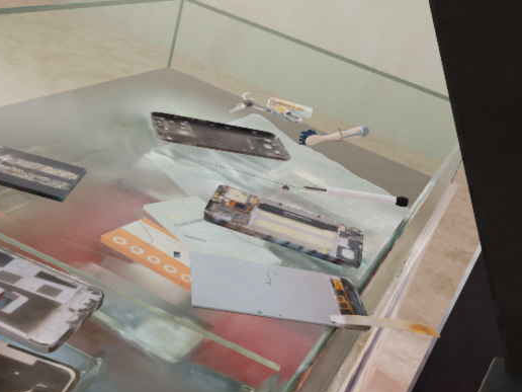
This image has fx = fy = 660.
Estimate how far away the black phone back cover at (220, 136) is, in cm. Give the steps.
True size ~ 14.9 cm
Opposite edges: (152, 125), (285, 148)
Size in the image = sqrt((285 - 152)**2 + (148 - 125)**2) = 135 px
Depth = focal length * true size / size in the image = 660 * 14.9 / 135 = 72.8 cm
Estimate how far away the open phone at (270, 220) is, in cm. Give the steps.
True size ~ 13.9 cm
Opposite edges: (209, 200), (361, 251)
Size in the image = sqrt((361 - 209)**2 + (251 - 200)**2) = 160 px
Depth = focal length * true size / size in the image = 660 * 13.9 / 160 = 57.3 cm
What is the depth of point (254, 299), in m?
0.469
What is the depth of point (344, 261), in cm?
54.7
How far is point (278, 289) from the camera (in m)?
0.489
